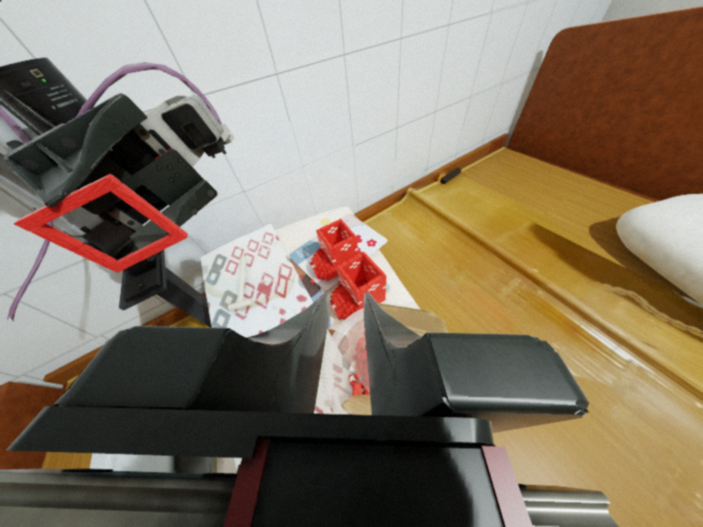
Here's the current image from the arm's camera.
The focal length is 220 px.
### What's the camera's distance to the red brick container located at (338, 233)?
494 mm

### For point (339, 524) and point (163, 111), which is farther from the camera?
Point (163, 111)

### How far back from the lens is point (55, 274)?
597 mm

